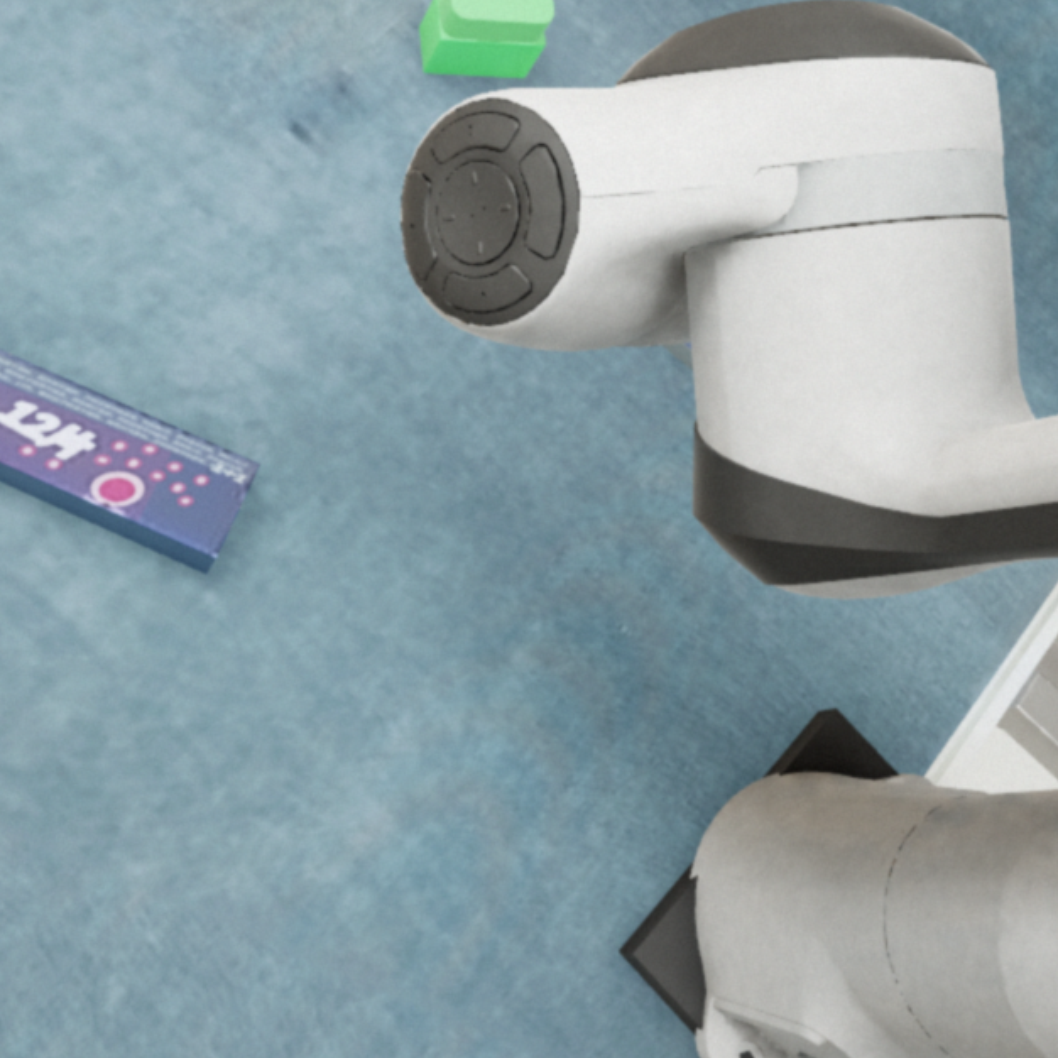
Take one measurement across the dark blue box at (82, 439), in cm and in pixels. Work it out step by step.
Actual span ≈ 6.1 cm
Endpoints: (53, 505), (103, 395)
Span in pixels = √((103 - 53)² + (505 - 395)²) = 121 px
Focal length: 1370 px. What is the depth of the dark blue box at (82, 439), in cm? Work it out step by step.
Distance from the camera = focal length · actual span / span in pixels = 1370 · 6.1 / 121 = 69.1 cm
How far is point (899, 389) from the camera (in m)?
0.388
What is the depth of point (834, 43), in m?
0.394
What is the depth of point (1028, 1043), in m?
0.479
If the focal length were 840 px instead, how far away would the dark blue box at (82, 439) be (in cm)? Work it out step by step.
Distance from the camera = focal length · actual span / span in pixels = 840 · 6.1 / 121 = 42.3 cm
